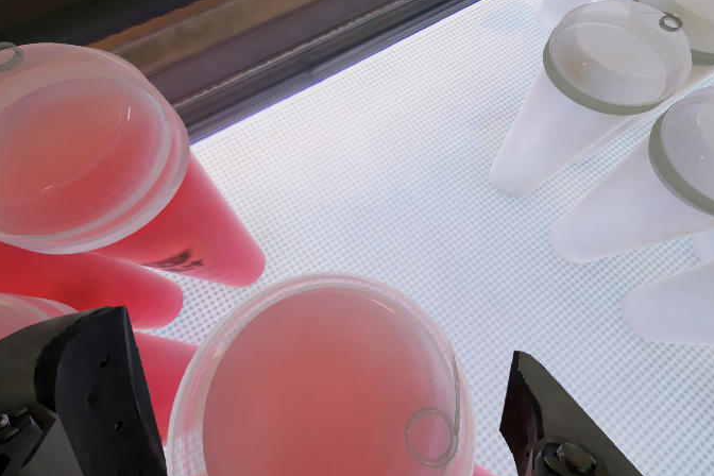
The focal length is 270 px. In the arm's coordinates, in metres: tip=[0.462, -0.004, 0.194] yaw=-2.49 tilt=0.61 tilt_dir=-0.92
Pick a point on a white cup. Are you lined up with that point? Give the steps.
White cup: at (604, 45)
Where the gripper would land if it went straight down: (357, 348)
Gap right in the picture ≈ 0.164 m
Gap up in the picture ≈ 0.189 m
Picture right, in the arm's axes = (cos(yaw), sin(yaw)) = (cos(-2.49), sin(-2.49)) = (-0.795, -0.606)
Picture up, in the arm's axes = (-sin(yaw), cos(yaw)) = (0.606, -0.795)
Move = gap right × picture right + gap up × picture up = 0.164 × (-0.795, -0.606) + 0.189 × (0.606, -0.795) = (-0.016, -0.250) m
New position = tip + move = (0.462, -0.004) + (-0.016, -0.250) = (0.446, -0.254) m
Length of the move = √((-0.016)² + (-0.250)²) = 0.251 m
Lined up (within 0.02 m)? 0.251 ≥ 0.02, so no
